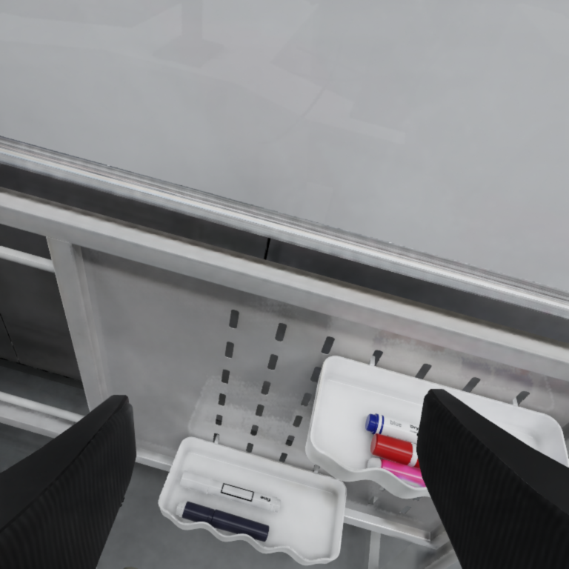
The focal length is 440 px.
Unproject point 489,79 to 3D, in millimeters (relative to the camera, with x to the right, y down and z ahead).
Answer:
(95, -95, 205)

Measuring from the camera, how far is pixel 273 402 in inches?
17.20

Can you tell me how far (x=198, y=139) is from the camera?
0.841 feet

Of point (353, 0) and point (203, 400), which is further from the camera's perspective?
point (203, 400)

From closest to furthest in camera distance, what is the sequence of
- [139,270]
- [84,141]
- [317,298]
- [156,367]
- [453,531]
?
1. [453,531]
2. [84,141]
3. [317,298]
4. [139,270]
5. [156,367]

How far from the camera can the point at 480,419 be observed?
0.330 feet

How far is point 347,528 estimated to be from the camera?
918 millimetres

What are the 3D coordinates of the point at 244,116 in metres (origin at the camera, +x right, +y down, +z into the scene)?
(-0.022, -0.091, 0.241)

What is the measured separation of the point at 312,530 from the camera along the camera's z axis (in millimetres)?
496

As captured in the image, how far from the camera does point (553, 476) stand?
0.257ft

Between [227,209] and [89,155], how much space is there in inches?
3.66

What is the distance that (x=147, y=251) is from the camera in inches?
12.55

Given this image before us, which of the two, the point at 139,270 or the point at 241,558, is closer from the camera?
the point at 139,270

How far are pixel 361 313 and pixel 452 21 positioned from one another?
18.4 cm

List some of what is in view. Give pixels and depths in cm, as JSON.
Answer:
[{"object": "dark blue marker", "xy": [257, 528], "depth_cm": 47.3}, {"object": "white marker", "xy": [229, 490], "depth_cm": 49.4}]

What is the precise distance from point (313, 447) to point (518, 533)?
0.25 meters

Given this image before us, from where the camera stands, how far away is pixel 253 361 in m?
0.40

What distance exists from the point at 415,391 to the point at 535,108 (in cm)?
23.8
